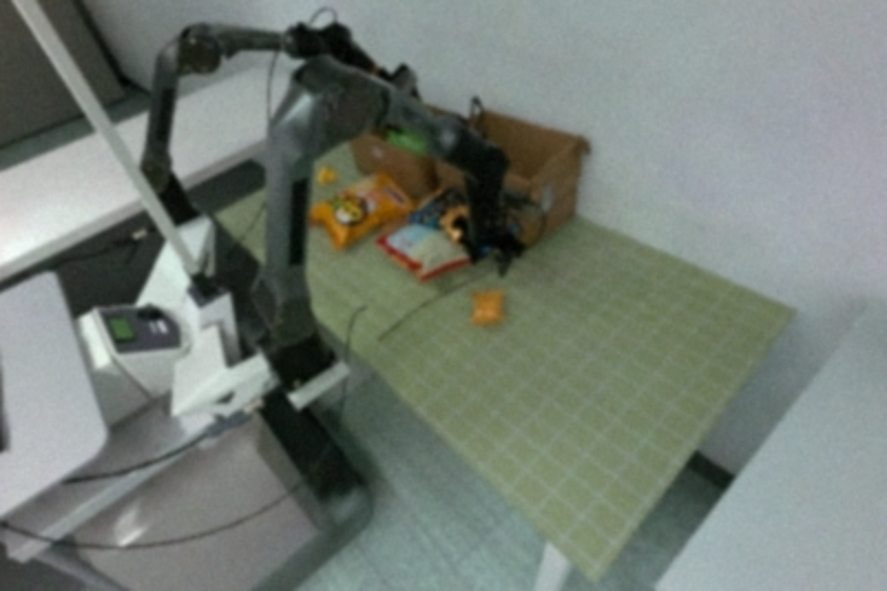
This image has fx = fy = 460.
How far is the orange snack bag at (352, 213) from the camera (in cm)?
113.6
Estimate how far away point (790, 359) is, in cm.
87.8
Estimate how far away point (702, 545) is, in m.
0.502
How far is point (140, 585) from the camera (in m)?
0.848
